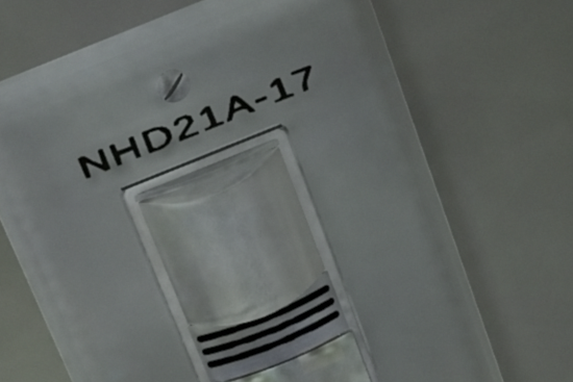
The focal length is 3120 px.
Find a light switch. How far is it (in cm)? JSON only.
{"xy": [166, 206], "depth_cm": 57.5}
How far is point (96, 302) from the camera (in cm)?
58.8
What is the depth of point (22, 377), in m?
0.599
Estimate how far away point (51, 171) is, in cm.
57.2
